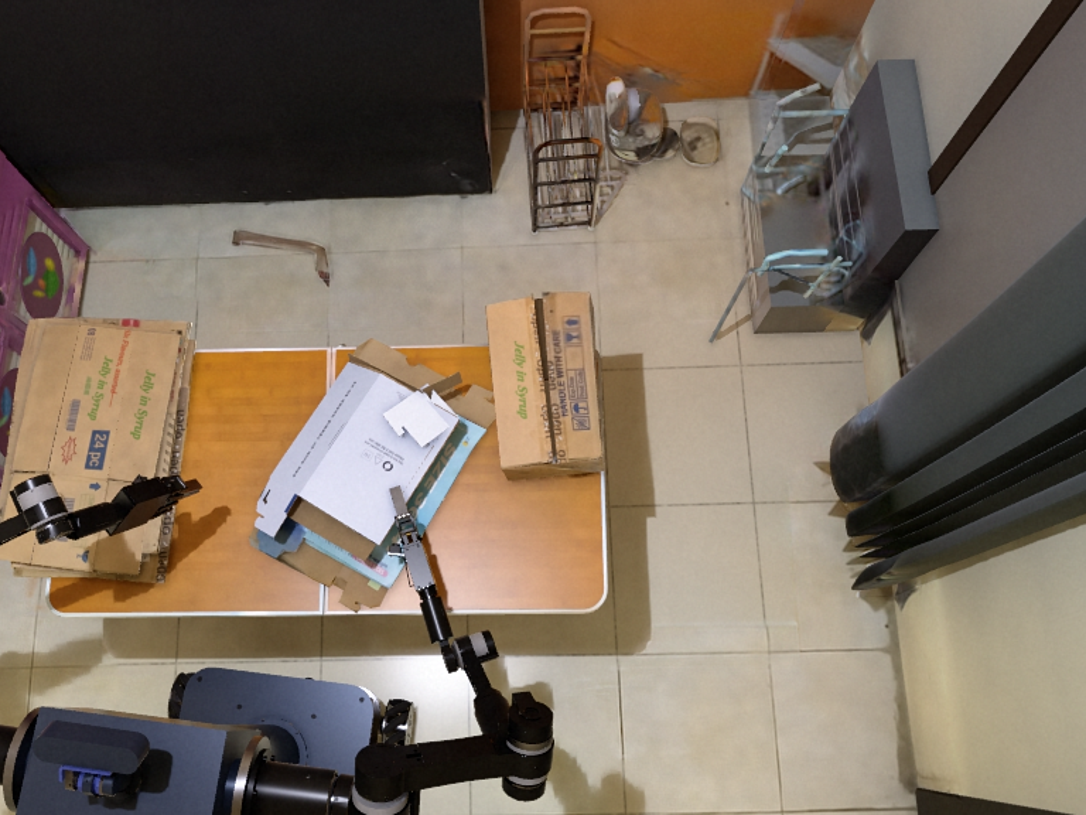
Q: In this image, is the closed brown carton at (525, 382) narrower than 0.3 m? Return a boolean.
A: true
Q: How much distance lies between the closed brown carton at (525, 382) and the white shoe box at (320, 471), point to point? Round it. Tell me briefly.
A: roughly 0.5 m
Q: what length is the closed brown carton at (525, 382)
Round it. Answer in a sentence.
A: It measures roughly 0.4 m.
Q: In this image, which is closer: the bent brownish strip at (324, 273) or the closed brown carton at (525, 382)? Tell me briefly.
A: the closed brown carton
